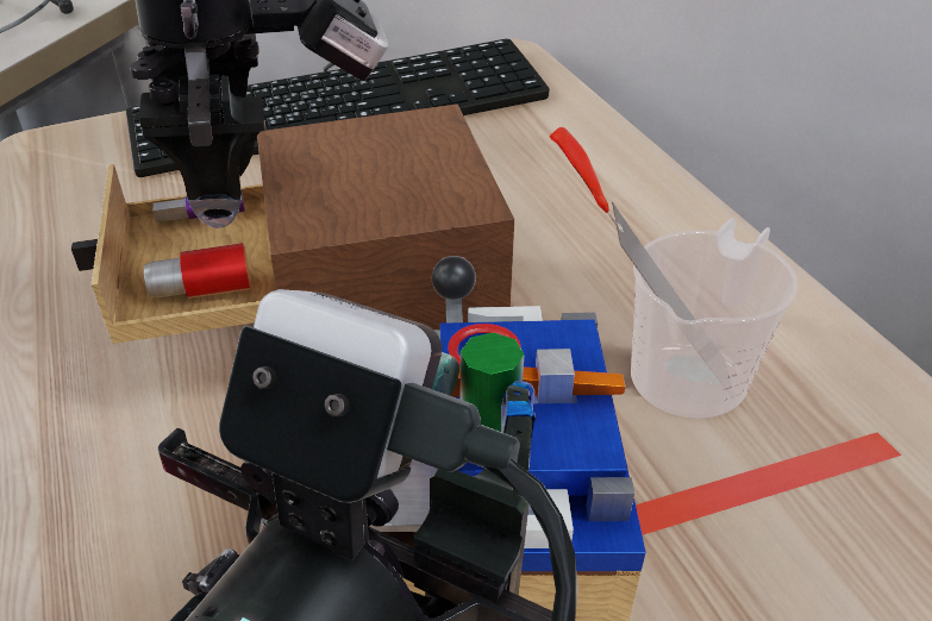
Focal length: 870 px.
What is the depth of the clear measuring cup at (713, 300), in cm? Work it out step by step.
Actual size ~ 11.7 cm
Opposite edges: (705, 417), (718, 229)
Size in the image = sqrt((718 - 705)**2 + (417 - 229)**2) = 188 px
Distance = focal length * actual size / size in the image = 870 * 11.7 / 188 = 54.1 cm
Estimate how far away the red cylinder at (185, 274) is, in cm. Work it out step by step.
Actual size ~ 6.5 cm
Opposite edges: (145, 281), (248, 265)
Size in the image = sqrt((248 - 145)**2 + (281 - 265)**2) = 104 px
Distance = focal length * actual size / size in the image = 870 * 6.5 / 104 = 54.4 cm
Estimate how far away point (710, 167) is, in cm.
102.9
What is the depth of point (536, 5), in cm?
99.7
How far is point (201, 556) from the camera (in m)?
0.51
